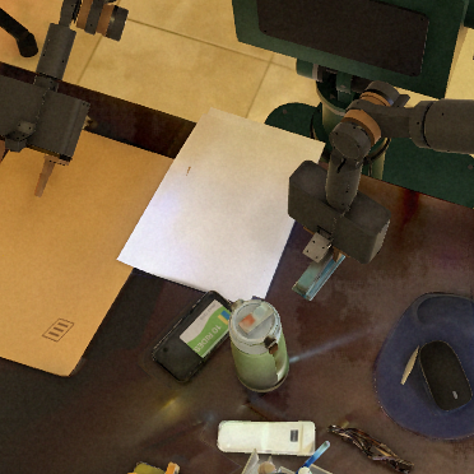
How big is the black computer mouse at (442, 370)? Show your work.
Actual size ~ 10.8 cm
Opposite edges: (431, 341), (457, 407)
Apparent size = sqrt((457 - 431)**2 + (407 - 341)**2) = 71 px
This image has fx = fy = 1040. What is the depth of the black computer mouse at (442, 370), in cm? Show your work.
Distance = focal length * actual size / apparent size = 1040 * 10.8 / 71 = 158.2 cm
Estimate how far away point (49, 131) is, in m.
1.569
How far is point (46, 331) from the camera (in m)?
1.646
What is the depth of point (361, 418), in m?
1.589
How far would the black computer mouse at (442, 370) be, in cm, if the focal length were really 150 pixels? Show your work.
Distance = focal length * actual size / apparent size = 150 * 10.8 / 71 = 22.8 cm
